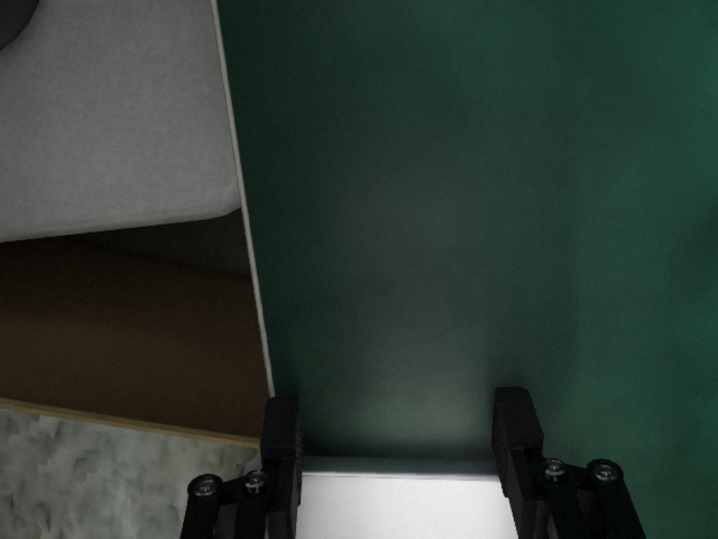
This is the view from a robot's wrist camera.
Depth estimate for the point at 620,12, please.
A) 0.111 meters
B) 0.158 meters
B) 0.158 meters
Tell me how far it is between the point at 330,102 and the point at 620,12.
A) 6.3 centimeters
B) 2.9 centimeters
A) 6.3 centimeters
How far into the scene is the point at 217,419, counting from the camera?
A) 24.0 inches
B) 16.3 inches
A) 24.0 inches
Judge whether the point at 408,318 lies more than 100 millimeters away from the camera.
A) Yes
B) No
A) Yes
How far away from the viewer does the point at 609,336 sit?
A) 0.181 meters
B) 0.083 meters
A) 0.181 meters
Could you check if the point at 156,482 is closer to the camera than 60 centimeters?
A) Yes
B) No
B) No
